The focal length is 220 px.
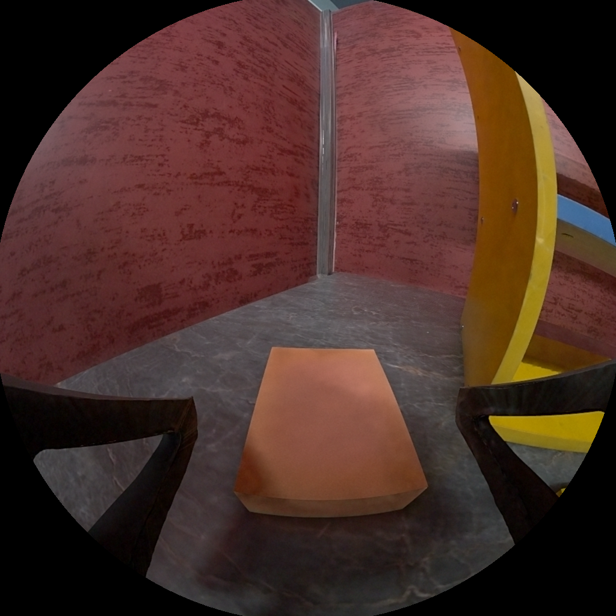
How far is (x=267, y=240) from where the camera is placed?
393 mm

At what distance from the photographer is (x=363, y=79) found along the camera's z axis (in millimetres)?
316

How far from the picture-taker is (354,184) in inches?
17.95

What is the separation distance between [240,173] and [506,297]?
0.375 m

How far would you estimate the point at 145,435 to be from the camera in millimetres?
35

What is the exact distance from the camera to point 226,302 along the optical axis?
351 mm

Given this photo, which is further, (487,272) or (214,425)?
(487,272)

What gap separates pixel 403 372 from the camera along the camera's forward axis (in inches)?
6.41

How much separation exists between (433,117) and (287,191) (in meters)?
0.373

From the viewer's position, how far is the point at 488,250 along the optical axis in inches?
5.64

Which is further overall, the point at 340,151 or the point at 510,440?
the point at 340,151

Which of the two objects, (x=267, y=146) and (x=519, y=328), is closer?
(x=519, y=328)

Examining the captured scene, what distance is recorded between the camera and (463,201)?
12.64 inches

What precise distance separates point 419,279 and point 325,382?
0.418 m

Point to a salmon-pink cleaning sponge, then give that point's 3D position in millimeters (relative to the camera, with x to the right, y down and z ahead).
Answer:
(323, 418), at (7, 50, 89)

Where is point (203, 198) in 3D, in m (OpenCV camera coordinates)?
(-0.151, -0.158, 0.262)

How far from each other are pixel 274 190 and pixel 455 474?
17.87 inches

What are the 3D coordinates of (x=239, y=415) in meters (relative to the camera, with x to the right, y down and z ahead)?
(-0.044, 0.068, 0.121)
